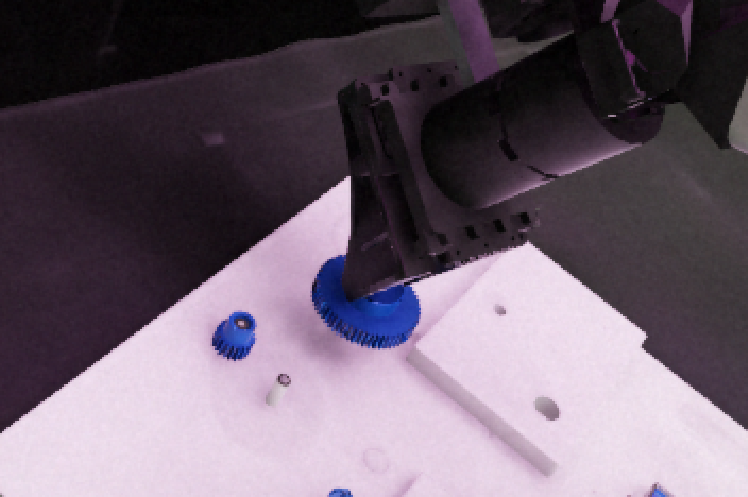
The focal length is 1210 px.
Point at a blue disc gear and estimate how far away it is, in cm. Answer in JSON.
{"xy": [375, 326], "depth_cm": 64.9}
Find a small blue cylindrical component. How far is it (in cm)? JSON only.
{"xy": [234, 345], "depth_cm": 64.5}
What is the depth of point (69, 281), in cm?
65.4
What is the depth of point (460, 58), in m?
0.578
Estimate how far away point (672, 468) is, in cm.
73.1
